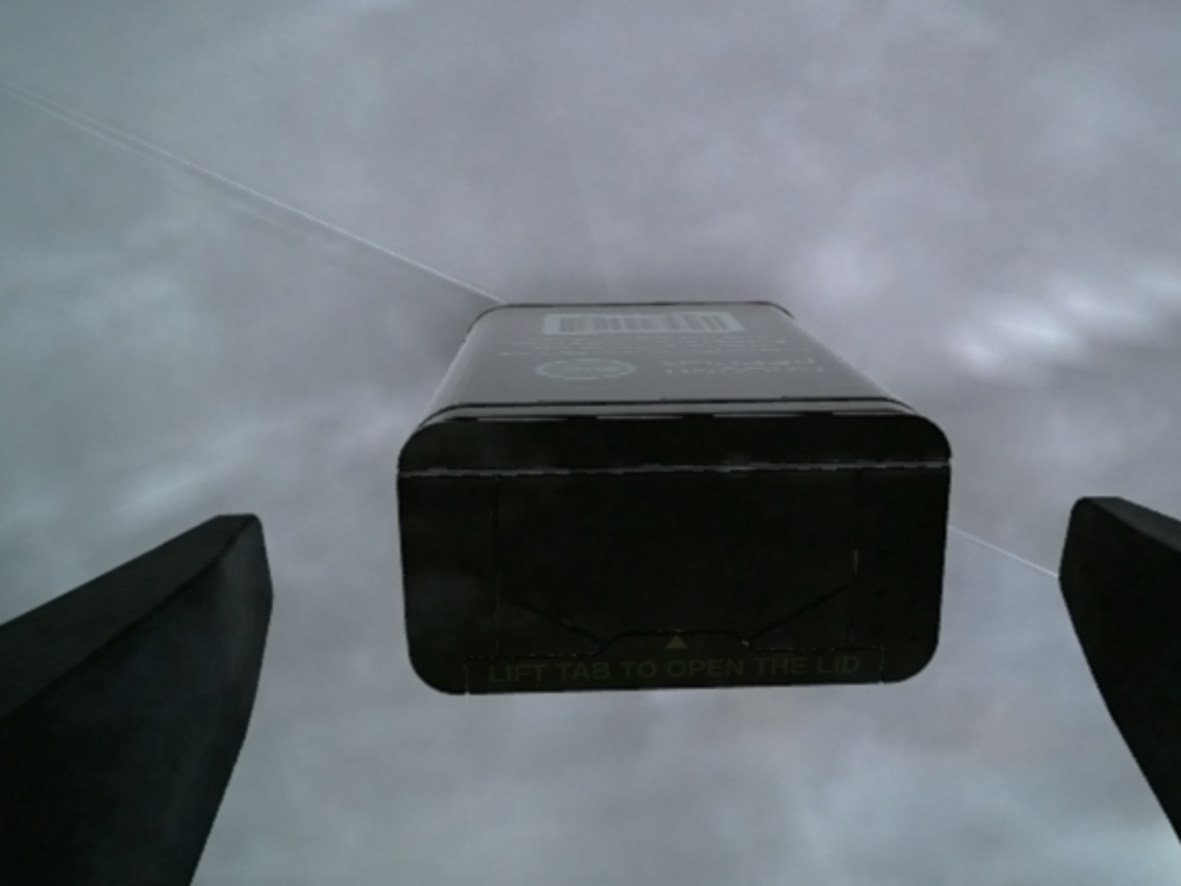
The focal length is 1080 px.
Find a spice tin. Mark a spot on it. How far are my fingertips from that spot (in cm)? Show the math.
Where the fingertips would meet: at (668, 562), depth ≈ 11.2 cm
Spice tin: at (589, 503), depth ≈ 11.2 cm
Forward = object depth - fingertip depth = 11.2 - 11.2 = 0.0 cm
Right of the fingertips ≈ -0.8 cm
Down from the fingertips ≈ -0.6 cm
Straight-line distance = √(forward² + right² + down²) = √(0.0² + (-0.8)² + (-0.6)²) = 1.0 cm
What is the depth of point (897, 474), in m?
0.112
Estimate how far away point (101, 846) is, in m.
0.075
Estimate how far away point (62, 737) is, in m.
0.070
